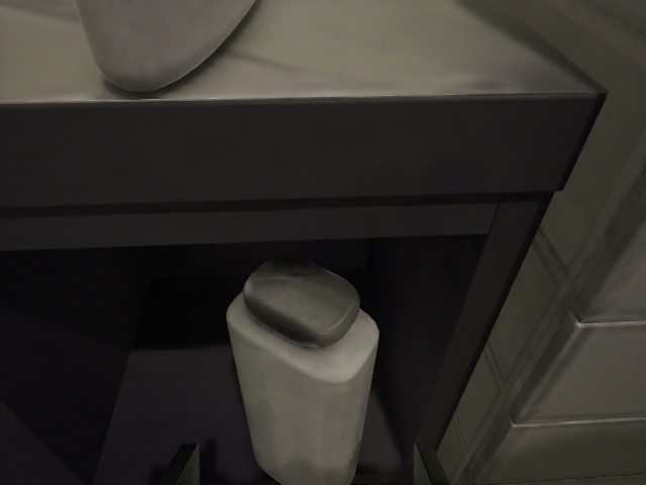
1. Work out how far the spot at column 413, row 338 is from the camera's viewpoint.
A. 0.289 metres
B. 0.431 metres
A
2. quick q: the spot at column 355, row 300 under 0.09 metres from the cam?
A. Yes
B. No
B
